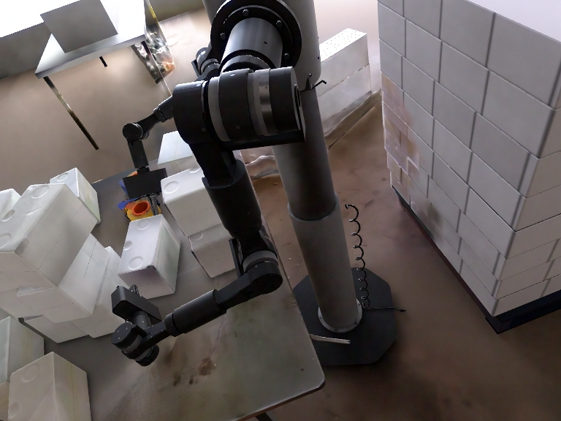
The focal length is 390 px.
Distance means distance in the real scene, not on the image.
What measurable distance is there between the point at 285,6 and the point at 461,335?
1599 mm

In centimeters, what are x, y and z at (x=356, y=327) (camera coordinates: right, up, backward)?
(35.6, -55.3, -182.2)

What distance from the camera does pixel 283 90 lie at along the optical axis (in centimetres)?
53.8

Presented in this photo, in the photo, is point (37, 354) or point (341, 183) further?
point (341, 183)

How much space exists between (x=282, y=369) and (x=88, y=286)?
23.05 inches

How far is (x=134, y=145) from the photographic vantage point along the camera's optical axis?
4.245 feet

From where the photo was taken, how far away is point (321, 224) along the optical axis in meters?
1.277

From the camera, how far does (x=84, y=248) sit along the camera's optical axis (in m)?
1.103

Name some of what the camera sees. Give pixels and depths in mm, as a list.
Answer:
- box (82, 392): 1063 mm

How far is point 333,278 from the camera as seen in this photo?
1.512m

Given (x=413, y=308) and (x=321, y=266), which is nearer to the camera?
(x=321, y=266)

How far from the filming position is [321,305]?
5.655 ft

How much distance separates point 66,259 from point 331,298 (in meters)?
1.023

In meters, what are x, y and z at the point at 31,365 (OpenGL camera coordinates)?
(-0.654, -0.407, -1.013)

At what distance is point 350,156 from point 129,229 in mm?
1779

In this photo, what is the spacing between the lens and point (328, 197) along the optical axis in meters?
1.234

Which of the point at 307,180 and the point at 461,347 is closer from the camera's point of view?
the point at 307,180

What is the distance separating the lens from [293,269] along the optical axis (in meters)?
2.173
